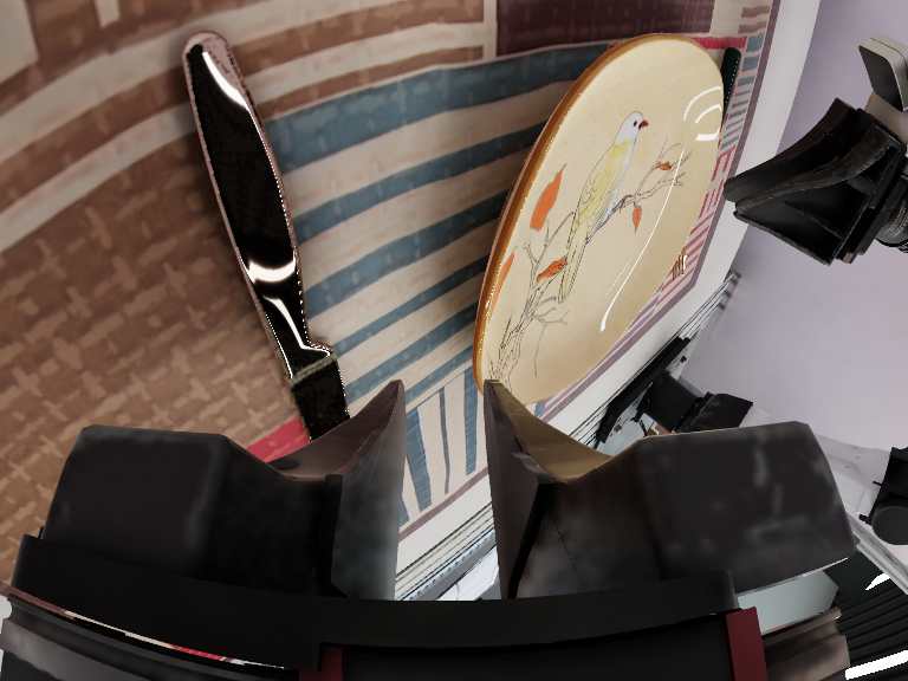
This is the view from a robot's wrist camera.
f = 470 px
<question>Is the gripper going to be short of the knife at (211,75) even after moving 24 mm in the direction it points? Format: JSON</question>
<answer>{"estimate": false}</answer>
<question>How far ahead along the tool axis is the beige round plate at (609,205) from the TCP, in mm? Format: JSON</question>
<answer>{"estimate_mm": 109}</answer>
<question>How far apart are the fingertips and the spot at pixel (455,95), in mm? Format: JSON</question>
<answer>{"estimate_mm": 89}</answer>
<question>Give the lateral move that would center the gripper on the beige round plate at (609,205). I need it in mm. Format: JSON Positive means right.</question>
<answer>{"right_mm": 82}</answer>
<question>Do I correct left or right to get aligned with the knife at (211,75)? Format: JSON</question>
<answer>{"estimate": "left"}</answer>
